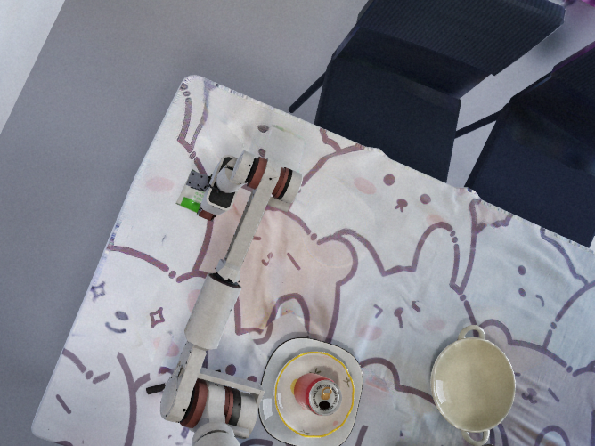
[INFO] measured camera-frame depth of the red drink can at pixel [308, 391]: 1.15 metres
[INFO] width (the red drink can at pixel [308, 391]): 0.06 metres
